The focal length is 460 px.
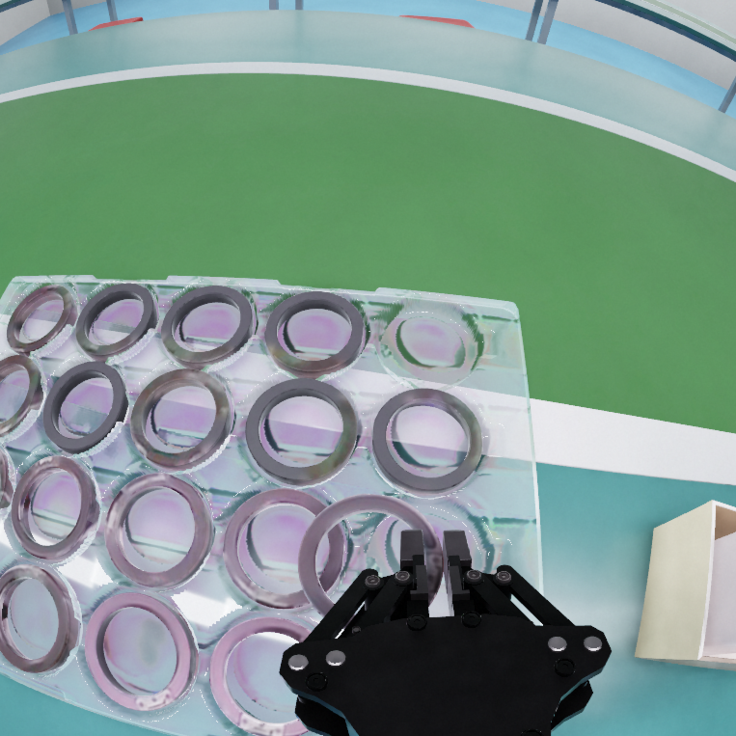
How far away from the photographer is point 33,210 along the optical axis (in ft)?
1.124

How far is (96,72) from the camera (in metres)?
0.526

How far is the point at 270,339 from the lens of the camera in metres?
0.254

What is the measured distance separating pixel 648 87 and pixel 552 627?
0.868 meters

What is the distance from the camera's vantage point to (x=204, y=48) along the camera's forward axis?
548 mm

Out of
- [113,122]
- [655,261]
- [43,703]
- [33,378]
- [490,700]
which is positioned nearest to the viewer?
[490,700]

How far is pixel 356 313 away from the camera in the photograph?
266 millimetres

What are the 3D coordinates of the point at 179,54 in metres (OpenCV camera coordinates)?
(-0.287, -0.463, 0.539)

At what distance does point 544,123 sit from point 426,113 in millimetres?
138

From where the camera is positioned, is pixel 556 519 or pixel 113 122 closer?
pixel 556 519

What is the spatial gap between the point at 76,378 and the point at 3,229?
9.41 inches

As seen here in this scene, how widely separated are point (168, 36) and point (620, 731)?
3.255 ft

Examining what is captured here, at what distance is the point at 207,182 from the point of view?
13.95 inches

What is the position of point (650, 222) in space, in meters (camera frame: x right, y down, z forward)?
(0.263, -0.141, 0.364)

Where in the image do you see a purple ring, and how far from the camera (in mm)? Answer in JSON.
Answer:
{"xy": [306, 566], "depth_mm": 165}

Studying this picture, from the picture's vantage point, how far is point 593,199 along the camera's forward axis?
1.220 feet

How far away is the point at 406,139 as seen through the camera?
0.400m

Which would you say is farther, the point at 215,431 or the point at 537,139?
the point at 537,139
